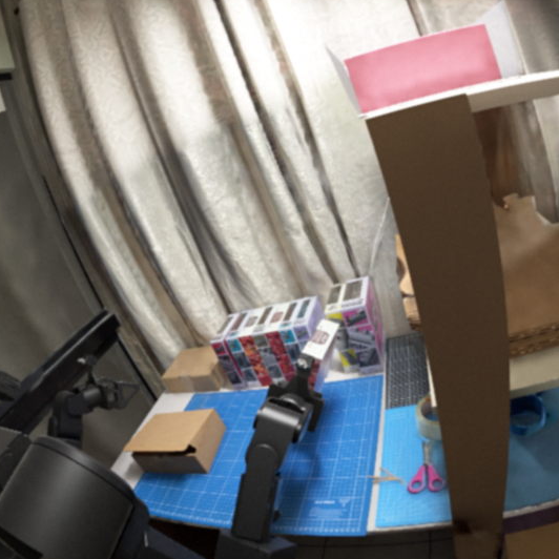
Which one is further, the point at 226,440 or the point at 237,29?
the point at 226,440

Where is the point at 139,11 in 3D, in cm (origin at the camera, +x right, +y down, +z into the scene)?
(-38.3, -71.5, 79.6)

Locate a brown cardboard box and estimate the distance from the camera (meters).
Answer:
(182, 446), 0.787 meters

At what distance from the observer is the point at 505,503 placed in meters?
0.478

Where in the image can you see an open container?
(387, 49)

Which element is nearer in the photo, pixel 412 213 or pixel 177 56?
pixel 412 213

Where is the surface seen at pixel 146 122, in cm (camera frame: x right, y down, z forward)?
(-38.2, -44.6, 98.0)

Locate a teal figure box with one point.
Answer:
[288, 339]

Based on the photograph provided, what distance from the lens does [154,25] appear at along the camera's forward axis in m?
0.815

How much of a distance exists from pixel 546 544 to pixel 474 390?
1.276ft

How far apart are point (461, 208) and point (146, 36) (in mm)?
938

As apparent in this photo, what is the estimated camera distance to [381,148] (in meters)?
0.278

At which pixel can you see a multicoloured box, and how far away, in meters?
(227,356), 1.051 meters

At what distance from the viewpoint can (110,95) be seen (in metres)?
0.938

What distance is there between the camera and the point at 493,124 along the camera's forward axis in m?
0.744

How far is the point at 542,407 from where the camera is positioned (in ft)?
1.895

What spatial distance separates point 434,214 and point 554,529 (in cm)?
58.5

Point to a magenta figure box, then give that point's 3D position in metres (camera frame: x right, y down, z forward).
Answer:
[359,308], at (0.187, 0.068, 0.873)

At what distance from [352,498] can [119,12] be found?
1330 millimetres

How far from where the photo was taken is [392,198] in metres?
0.294

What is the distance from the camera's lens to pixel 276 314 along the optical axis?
3.467 ft
